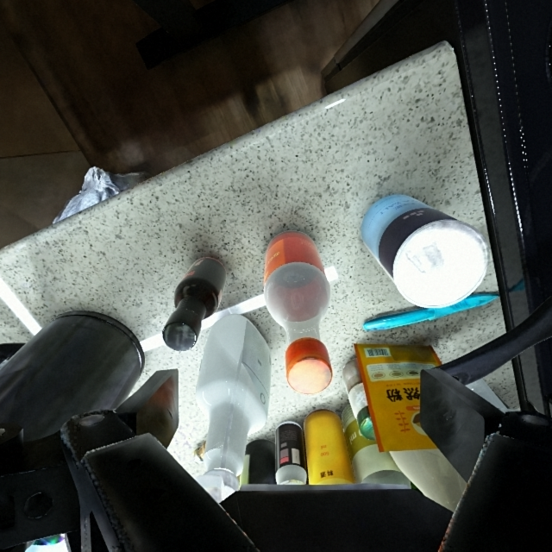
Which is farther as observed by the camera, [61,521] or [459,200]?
[459,200]

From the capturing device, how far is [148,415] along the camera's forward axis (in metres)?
0.091

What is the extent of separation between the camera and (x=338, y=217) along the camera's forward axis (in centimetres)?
42.7

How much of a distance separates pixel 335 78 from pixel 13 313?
36.44 inches

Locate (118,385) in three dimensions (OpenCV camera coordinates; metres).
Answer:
(-0.202, 0.140, 0.431)

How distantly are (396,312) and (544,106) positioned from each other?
0.926 feet

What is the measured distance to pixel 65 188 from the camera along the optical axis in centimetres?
94.9

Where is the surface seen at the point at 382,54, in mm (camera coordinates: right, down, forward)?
(176, -365, 555)

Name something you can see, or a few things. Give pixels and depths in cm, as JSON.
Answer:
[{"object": "spray bottle", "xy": [229, 373], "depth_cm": 36.5}, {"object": "sauce bottle", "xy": [291, 274], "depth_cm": 30.6}, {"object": "salt canister", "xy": [419, 241], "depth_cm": 29.8}]

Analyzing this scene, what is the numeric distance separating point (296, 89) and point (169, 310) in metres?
0.960

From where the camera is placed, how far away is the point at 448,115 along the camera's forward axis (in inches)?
15.01

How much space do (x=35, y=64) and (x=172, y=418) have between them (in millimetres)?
1442

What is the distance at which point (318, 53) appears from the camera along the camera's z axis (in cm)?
108.6

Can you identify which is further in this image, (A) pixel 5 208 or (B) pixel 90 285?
(A) pixel 5 208

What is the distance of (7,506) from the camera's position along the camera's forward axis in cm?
6.8

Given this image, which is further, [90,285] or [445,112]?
[90,285]

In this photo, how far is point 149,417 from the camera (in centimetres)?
9.1

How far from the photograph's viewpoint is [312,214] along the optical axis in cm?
42.5
